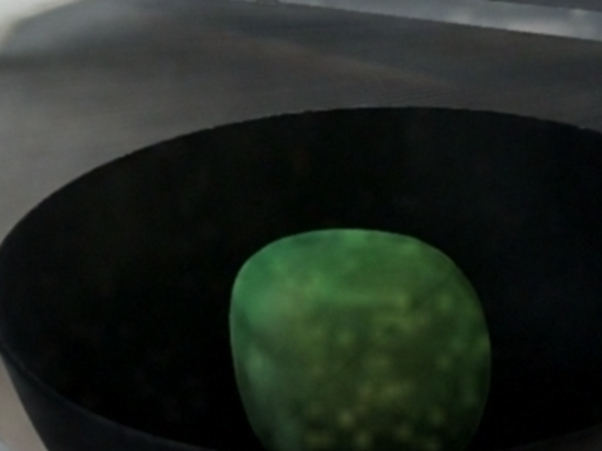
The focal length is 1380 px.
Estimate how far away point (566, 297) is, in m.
0.359
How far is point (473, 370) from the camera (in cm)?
30.2
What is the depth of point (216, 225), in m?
0.388
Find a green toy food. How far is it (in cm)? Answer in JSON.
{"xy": [317, 359], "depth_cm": 29.6}
